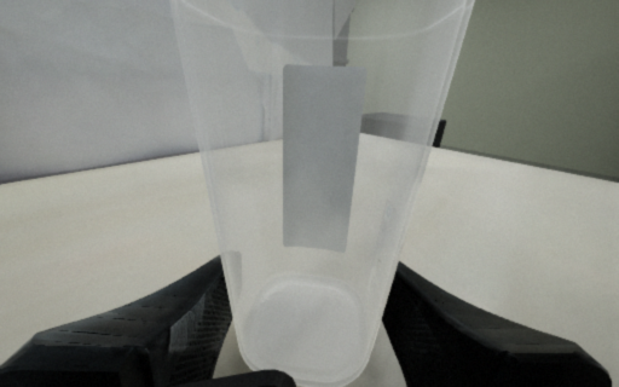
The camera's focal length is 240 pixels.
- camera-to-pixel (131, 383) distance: 43 mm
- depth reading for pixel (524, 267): 177 mm
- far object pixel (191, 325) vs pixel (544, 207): pixel (544, 207)
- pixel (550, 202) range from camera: 285 mm
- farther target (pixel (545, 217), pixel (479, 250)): pixel (545, 217)
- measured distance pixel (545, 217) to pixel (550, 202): 53 mm
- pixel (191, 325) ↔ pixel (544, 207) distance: 365 mm
